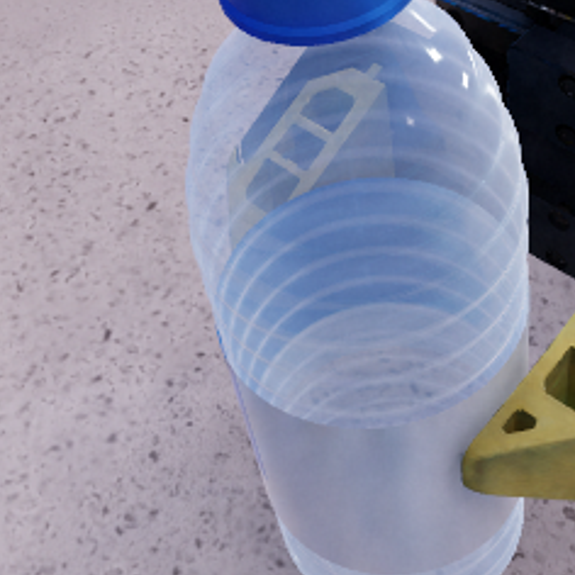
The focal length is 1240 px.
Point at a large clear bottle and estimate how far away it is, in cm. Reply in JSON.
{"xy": [339, 218], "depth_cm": 20.1}
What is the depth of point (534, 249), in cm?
32.4
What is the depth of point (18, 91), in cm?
49.6
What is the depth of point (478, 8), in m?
0.298
